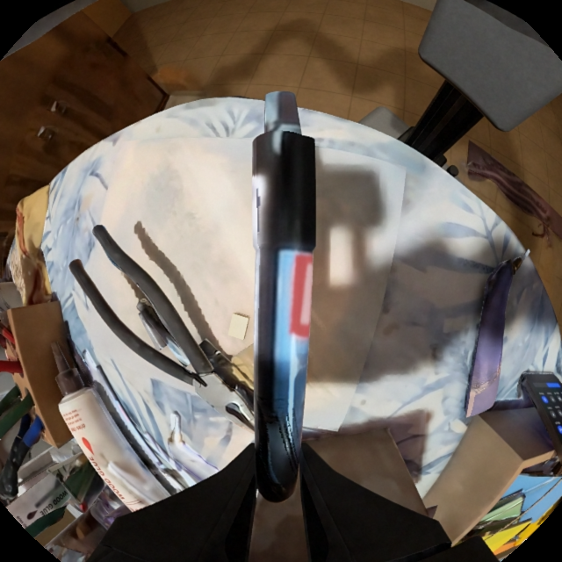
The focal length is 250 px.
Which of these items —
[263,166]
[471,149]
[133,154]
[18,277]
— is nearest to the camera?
[263,166]

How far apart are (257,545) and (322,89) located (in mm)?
1335

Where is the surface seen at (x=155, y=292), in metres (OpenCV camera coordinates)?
(-0.088, 0.008, 0.158)

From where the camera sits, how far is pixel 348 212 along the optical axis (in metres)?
0.174

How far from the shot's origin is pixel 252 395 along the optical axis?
0.586 feet

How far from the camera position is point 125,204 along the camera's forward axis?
0.661ft

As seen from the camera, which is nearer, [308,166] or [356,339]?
[308,166]

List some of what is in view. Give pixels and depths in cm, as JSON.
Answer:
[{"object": "white glue bottle", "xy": [82, 413], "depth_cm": 17.8}, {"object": "dark grey pliers", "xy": [228, 396], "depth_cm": 16.0}, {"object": "marker pen", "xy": [277, 157], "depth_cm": 7.7}]

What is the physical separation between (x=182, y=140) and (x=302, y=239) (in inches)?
7.45

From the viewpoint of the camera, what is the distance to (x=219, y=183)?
0.186 metres

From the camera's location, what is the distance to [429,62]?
0.190m

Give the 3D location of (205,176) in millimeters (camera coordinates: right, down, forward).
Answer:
(-63, -88, 188)

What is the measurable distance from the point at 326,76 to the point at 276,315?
1.295m

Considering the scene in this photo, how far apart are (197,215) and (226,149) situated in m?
0.062

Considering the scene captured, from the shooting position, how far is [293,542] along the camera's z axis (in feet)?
0.268

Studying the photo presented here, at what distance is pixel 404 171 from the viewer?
6.50 inches

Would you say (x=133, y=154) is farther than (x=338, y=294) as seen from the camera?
Yes

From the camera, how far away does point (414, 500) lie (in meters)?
0.089
